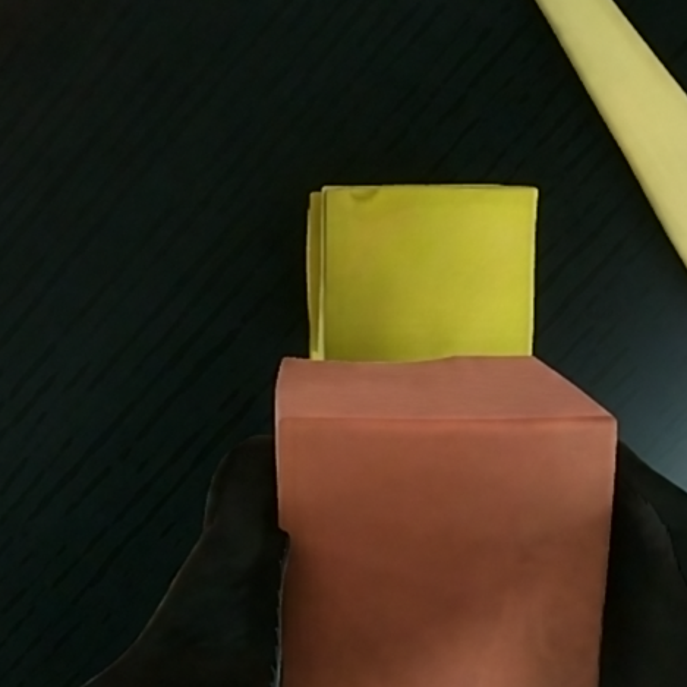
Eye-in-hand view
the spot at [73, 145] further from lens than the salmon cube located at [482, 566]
Yes.
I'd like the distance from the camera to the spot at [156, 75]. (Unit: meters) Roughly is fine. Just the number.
0.21
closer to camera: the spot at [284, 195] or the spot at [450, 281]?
spot at [450, 281]
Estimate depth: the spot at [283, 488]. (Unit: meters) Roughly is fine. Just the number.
0.09
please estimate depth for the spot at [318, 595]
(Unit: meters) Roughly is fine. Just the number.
0.10
